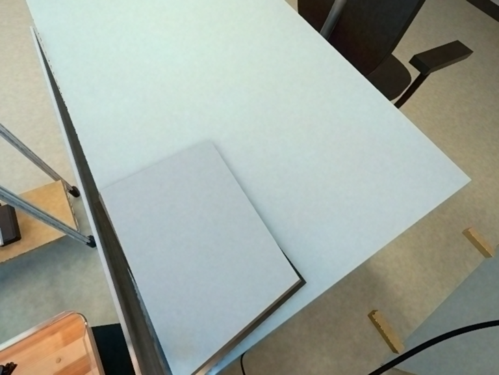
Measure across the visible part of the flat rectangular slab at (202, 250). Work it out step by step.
True size ≈ 31.0 cm
Opposite edges: (161, 162), (244, 338)
Apparent size = sqrt((244 - 161)^2 + (338 - 162)^2) = 195 px
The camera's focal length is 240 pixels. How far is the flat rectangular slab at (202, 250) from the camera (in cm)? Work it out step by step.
Depth = focal length * true size / apparent size = 240 * 31.0 / 195 = 38.2 cm
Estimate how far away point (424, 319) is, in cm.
106.7
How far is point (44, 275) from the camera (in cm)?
93.3
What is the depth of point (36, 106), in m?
1.281
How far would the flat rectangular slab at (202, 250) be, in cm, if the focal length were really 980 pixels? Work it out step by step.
Depth = focal length * true size / apparent size = 980 * 31.0 / 195 = 155.8 cm
